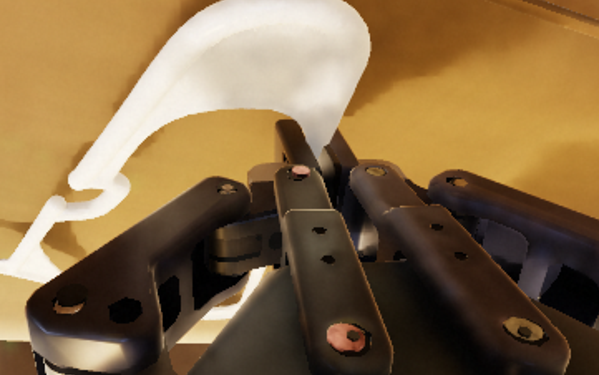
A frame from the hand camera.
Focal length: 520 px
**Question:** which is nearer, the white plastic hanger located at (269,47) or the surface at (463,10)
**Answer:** the white plastic hanger located at (269,47)

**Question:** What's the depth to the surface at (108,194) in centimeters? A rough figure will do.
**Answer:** roughly 17 cm

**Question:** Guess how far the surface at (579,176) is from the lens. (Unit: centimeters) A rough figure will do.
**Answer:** roughly 26 cm

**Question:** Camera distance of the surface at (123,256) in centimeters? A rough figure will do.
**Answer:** roughly 10 cm

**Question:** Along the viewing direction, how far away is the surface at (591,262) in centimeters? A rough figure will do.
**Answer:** roughly 11 cm

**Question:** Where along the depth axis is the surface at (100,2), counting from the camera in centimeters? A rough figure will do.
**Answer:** roughly 13 cm

